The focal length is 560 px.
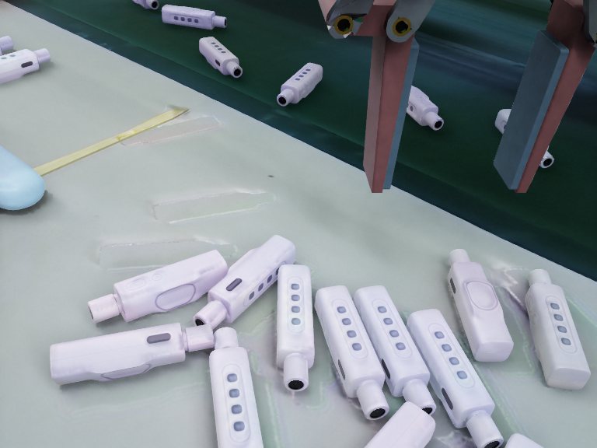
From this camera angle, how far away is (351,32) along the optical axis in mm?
178

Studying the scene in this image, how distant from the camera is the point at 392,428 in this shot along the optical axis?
0.601 ft

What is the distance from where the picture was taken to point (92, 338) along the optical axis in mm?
200

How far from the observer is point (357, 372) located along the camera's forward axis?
20.0 centimetres

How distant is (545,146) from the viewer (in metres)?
0.217

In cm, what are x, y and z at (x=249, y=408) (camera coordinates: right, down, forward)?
(-1.6, 6.1, 18.6)

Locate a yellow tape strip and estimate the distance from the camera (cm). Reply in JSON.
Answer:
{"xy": [43, 169], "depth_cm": 30.3}

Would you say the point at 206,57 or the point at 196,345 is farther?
the point at 206,57

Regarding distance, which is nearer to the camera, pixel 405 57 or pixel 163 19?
pixel 405 57

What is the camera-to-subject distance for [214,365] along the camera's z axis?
0.654 ft

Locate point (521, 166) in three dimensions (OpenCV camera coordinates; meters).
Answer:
(0.088, -0.023, 0.223)

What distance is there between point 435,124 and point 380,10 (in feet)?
0.679

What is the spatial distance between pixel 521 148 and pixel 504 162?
0.015 metres

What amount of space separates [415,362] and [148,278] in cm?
10.9

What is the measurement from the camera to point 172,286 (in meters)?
0.226

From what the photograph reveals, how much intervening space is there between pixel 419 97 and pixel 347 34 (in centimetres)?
22.3

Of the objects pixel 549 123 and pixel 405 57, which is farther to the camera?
pixel 549 123

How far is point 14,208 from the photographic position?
0.883 feet
